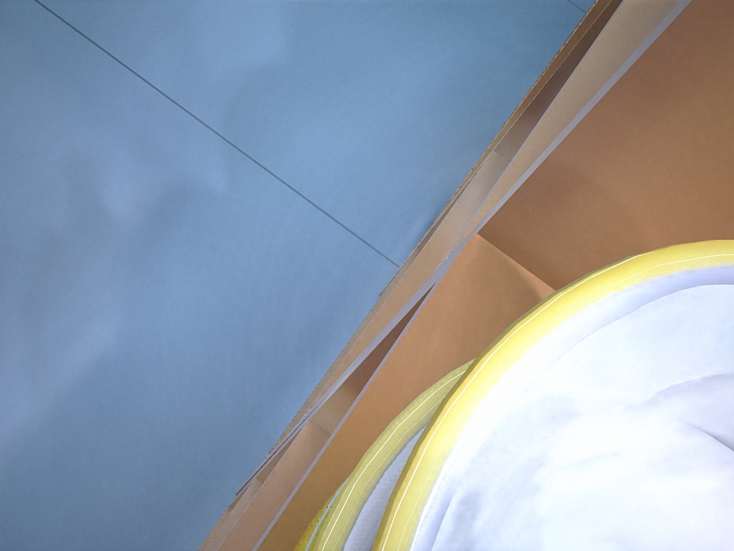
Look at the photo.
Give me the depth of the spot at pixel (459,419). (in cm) 10.2 cm, roughly.
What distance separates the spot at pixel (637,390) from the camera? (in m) It's roughly 0.128 m from the lens.
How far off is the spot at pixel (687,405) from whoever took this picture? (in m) 0.147 m, roughly.
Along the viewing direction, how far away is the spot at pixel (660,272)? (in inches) 4.5 in or so.
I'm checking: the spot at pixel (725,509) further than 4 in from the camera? Yep
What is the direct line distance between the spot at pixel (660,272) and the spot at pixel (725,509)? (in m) About 0.065 m apart.
